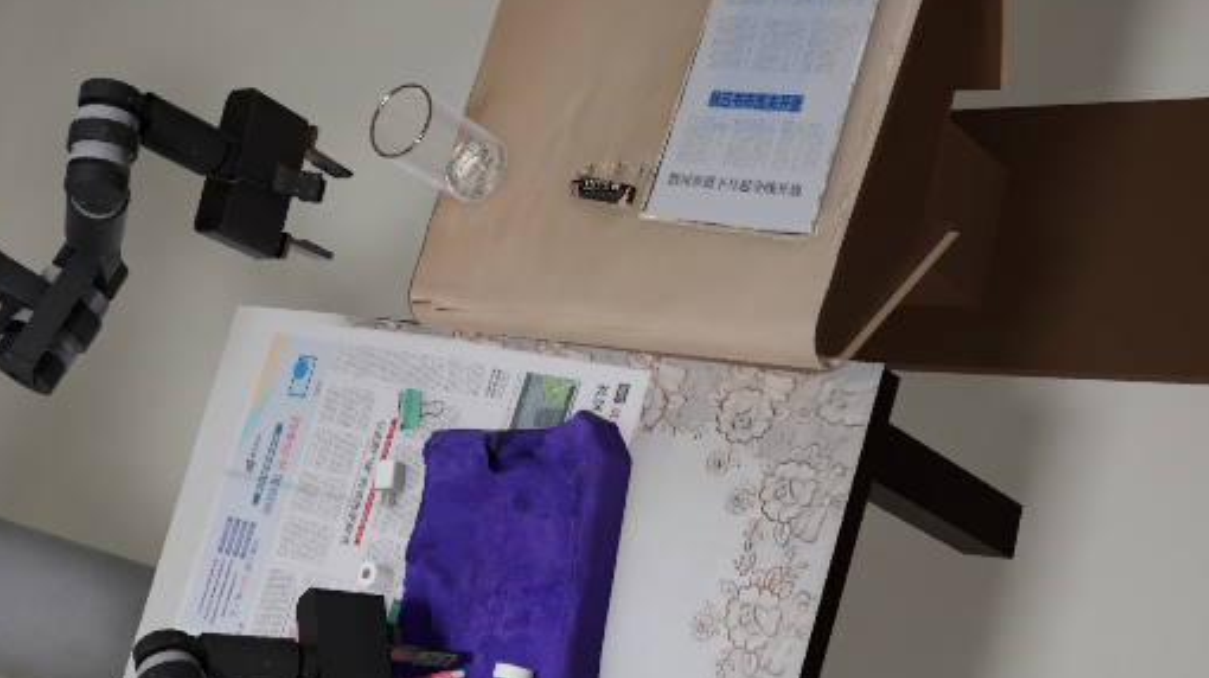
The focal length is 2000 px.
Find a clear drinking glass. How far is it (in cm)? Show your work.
Position in the image: (468, 174)
Opposite edges: (379, 106), (497, 185)
Size in pixels = sqrt((497 - 379)^2 + (185 - 106)^2) = 142 px
Physical size: about 14.7 cm
Depth = focal length * physical size / size in pixels = 2000 * 14.7 / 142 = 207.0 cm
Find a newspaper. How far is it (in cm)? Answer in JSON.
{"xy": [726, 117], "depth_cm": 190.8}
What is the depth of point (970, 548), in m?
2.126
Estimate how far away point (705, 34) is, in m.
1.956
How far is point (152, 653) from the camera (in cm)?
178.9
